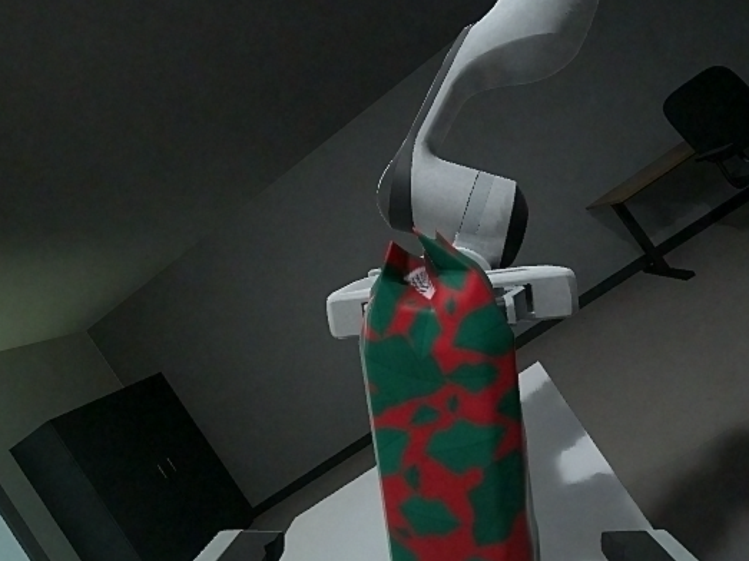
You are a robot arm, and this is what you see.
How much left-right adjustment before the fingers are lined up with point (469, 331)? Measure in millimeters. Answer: right by 15 millimetres
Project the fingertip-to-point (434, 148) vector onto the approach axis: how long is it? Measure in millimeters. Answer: 314 millimetres
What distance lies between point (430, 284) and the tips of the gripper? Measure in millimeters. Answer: 110 millimetres
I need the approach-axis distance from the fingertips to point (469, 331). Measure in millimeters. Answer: 64 millimetres
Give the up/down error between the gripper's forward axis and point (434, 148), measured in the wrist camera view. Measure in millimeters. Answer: up by 250 millimetres
